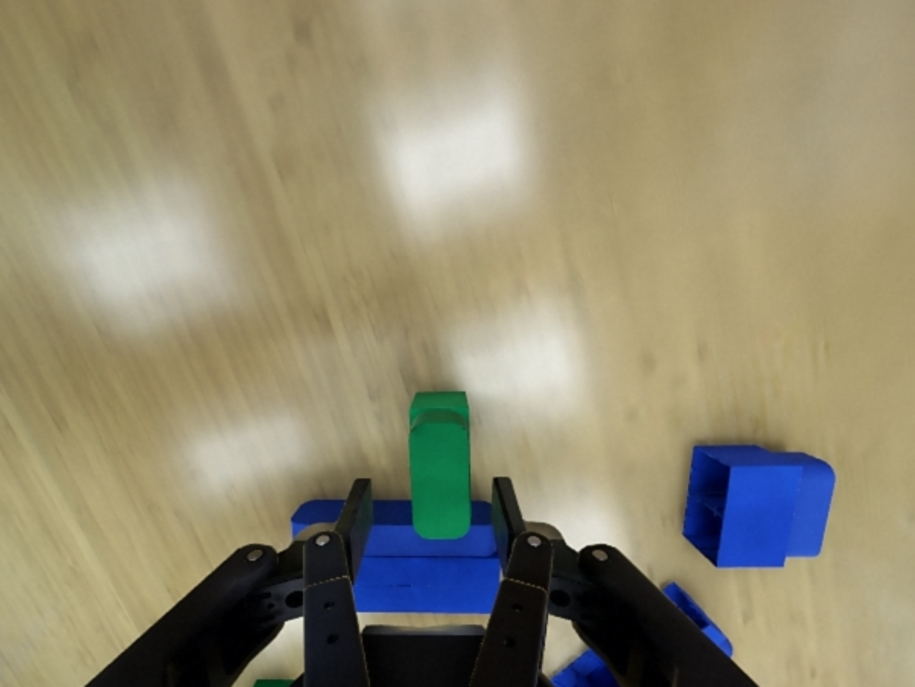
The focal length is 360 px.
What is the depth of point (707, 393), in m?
0.218
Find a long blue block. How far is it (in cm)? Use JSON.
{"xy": [373, 596], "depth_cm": 21.4}
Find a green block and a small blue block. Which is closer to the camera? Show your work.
Green block: at (445, 453), depth ~ 16.7 cm
Small blue block: at (778, 515), depth ~ 19.8 cm
Compare the depths: 16.7 < 19.8
Closer to the camera: green block
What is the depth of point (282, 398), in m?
0.224
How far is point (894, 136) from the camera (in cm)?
18.8
